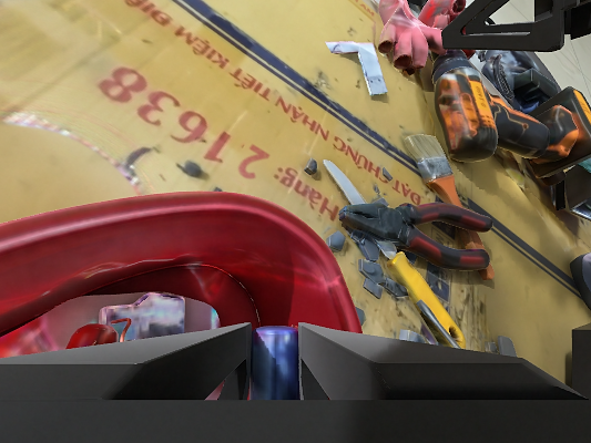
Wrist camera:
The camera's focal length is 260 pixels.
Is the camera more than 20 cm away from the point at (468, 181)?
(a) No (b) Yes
b
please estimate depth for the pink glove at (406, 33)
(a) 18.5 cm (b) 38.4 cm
b
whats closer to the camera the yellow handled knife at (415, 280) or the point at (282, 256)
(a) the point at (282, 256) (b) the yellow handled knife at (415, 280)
a
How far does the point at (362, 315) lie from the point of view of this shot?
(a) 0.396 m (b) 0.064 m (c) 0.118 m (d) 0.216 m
d
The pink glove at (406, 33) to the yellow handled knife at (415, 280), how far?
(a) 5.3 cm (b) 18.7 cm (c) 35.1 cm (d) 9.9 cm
c
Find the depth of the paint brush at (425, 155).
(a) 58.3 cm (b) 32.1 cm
b
